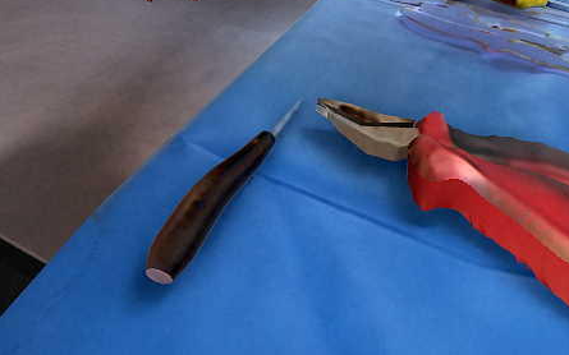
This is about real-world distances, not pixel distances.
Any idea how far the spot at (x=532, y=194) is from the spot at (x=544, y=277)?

32mm.

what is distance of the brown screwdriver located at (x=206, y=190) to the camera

124mm.

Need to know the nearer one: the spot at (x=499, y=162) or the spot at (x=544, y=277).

The spot at (x=544, y=277).

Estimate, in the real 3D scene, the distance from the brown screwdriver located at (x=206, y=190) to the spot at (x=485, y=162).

118mm.

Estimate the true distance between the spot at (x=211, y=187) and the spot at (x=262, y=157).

30mm.

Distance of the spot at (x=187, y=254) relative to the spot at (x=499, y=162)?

137mm.

